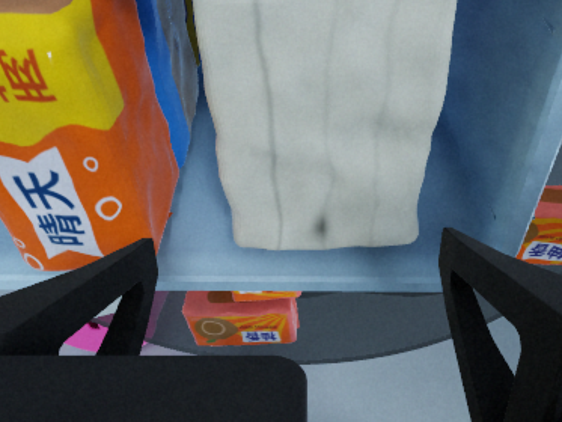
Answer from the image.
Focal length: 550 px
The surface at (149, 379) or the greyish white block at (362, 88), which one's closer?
surface at (149, 379)
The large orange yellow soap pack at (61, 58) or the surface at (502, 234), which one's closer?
large orange yellow soap pack at (61, 58)
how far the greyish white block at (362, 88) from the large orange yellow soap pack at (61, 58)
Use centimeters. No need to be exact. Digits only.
10
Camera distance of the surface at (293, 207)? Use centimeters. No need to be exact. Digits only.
24
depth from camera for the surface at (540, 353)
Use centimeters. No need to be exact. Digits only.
10
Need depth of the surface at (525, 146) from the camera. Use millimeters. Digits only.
206
